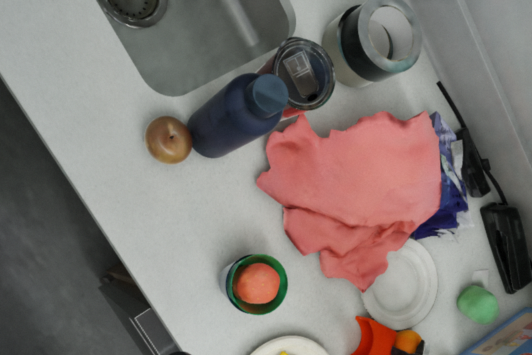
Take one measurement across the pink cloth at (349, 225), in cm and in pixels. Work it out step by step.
Physical size ≈ 23.7 cm
Endpoints: (347, 128), (351, 282)
Apparent size = sqrt((351 - 347)^2 + (282 - 128)^2) = 154 px
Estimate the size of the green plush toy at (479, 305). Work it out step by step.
Physical size ≈ 7.9 cm
Endpoints: (460, 292), (497, 317)
Apparent size = sqrt((497 - 460)^2 + (317 - 292)^2) = 45 px
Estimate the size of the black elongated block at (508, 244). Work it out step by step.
Physical size ≈ 16.1 cm
Endpoints: (497, 203), (521, 288)
Apparent size = sqrt((521 - 497)^2 + (288 - 203)^2) = 88 px
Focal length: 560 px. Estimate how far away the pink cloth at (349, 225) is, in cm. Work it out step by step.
Depth = focal length * physical size / apparent size = 560 * 23.7 / 154 = 86.2 cm
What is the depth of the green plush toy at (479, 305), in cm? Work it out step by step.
Depth = focal length * physical size / apparent size = 560 * 7.9 / 45 = 98.3 cm
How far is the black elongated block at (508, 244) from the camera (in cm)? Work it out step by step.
Depth = focal length * physical size / apparent size = 560 * 16.1 / 88 = 102.5 cm
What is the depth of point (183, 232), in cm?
79.3
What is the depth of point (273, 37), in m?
0.957
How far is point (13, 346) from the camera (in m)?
1.474
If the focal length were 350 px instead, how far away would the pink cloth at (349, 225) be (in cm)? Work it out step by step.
Depth = focal length * physical size / apparent size = 350 * 23.7 / 154 = 53.9 cm
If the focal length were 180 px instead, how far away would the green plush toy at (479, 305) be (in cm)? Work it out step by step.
Depth = focal length * physical size / apparent size = 180 * 7.9 / 45 = 31.6 cm
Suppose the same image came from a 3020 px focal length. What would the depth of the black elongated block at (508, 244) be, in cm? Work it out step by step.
Depth = focal length * physical size / apparent size = 3020 * 16.1 / 88 = 552.5 cm
